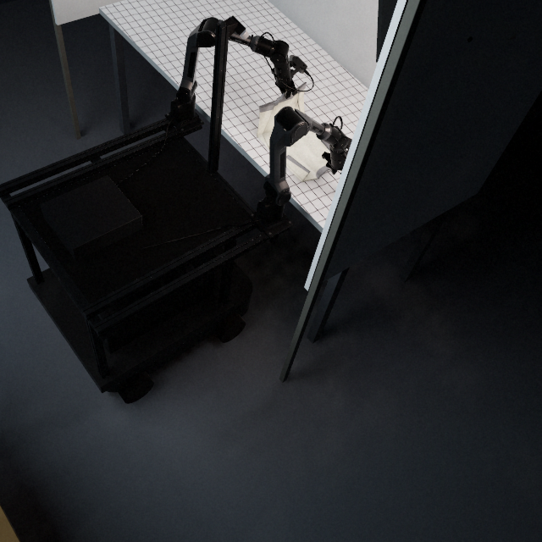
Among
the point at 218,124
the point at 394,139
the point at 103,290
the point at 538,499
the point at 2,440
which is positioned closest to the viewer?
the point at 394,139

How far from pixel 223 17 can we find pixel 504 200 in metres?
1.93

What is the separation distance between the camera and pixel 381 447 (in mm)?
2448

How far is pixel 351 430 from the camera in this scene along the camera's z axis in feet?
8.11

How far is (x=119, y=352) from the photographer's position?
2.27m

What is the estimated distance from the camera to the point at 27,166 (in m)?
3.08

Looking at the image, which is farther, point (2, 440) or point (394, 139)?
point (2, 440)

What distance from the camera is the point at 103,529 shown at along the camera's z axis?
212.5cm

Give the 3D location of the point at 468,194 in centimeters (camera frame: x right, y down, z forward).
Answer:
(79.9, -31.0, 231.7)

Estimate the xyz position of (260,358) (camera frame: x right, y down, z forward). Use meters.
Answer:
(-0.048, 0.400, 2.613)

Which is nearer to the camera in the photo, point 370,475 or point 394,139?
point 394,139

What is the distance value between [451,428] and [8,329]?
2007 mm

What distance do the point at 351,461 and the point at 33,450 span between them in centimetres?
128.3

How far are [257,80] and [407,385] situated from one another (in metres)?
1.54

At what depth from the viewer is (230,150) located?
336.2 centimetres

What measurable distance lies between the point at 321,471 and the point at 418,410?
541 mm

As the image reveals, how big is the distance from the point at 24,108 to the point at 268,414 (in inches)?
89.85

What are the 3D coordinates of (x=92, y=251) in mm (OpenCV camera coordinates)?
(-604, -67, 1944)

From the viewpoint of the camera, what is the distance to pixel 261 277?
9.422 feet

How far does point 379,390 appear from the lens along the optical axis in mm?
2600

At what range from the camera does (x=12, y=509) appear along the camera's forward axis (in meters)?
2.12

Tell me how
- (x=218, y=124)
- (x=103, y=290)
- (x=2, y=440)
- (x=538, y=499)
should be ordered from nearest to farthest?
(x=103, y=290)
(x=218, y=124)
(x=2, y=440)
(x=538, y=499)

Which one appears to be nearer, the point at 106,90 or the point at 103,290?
the point at 103,290
